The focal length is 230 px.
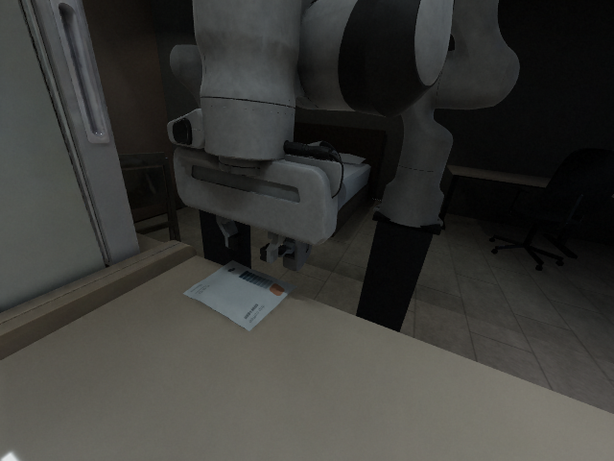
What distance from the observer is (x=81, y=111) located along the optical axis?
0.834ft

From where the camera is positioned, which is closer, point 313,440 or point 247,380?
point 313,440

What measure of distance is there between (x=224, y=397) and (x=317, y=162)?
8.69 inches

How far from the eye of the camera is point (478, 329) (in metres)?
1.488

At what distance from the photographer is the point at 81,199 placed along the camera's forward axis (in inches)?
10.72

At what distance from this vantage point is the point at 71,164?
257 millimetres

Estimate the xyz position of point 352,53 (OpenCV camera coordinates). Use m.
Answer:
(0.035, -0.134, 0.177)

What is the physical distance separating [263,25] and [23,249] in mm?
316

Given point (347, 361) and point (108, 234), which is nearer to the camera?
point (347, 361)

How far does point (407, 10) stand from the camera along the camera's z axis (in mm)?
155

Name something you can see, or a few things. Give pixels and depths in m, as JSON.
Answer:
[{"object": "white packet", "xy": [243, 296], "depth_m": 0.308}]

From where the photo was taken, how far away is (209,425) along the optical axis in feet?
0.597

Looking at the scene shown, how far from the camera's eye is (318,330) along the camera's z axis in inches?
10.81

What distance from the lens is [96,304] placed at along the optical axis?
0.905ft

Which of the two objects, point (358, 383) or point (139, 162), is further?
point (139, 162)

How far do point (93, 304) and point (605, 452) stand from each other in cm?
50.7

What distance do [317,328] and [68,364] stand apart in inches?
9.46

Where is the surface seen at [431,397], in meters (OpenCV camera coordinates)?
(0.115, 0.154, 0.216)
